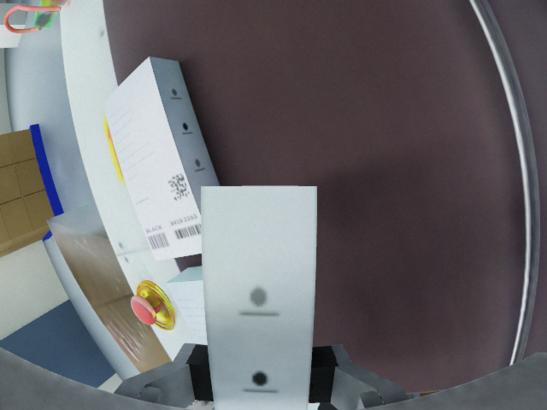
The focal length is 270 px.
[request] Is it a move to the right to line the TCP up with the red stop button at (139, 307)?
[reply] no
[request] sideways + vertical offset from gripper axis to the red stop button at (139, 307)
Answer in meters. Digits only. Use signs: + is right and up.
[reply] -0.161, -0.071
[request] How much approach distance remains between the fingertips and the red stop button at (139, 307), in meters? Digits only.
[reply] 0.192
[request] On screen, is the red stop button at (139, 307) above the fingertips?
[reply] yes
